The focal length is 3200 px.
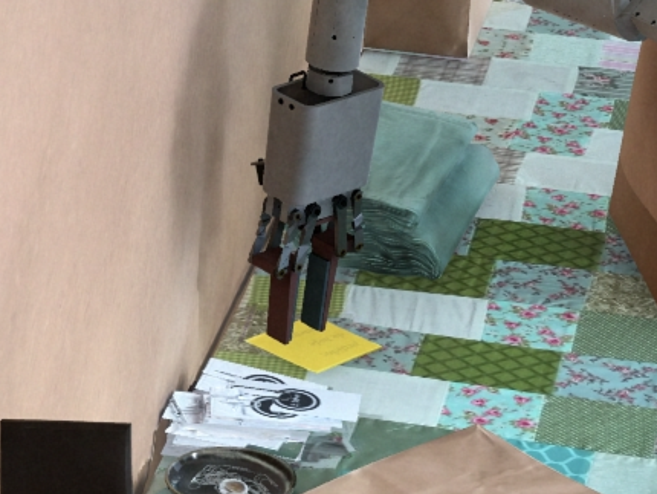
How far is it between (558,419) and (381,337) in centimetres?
18.5

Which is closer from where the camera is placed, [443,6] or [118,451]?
[118,451]

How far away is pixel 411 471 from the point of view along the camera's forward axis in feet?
7.10

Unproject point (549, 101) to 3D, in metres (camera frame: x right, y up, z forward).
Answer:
(0.209, 0.137, 3.021)

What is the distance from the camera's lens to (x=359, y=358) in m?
2.47

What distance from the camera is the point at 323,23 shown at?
2.30 m

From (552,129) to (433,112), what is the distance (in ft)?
0.63

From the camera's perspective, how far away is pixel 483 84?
305.3cm

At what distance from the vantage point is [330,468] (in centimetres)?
229.1

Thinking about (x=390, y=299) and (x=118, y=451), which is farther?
(x=390, y=299)

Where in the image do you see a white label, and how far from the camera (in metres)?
(237, 404), 2.305 metres

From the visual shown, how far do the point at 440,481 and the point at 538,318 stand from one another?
425mm

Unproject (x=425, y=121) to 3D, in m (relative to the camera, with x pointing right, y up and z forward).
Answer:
(0.084, 0.109, 2.774)

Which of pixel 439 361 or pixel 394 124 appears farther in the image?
pixel 394 124

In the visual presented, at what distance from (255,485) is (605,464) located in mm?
264

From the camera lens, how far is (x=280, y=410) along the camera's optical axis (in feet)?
7.57

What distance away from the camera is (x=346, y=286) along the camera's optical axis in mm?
2593

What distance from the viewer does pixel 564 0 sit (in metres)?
2.15
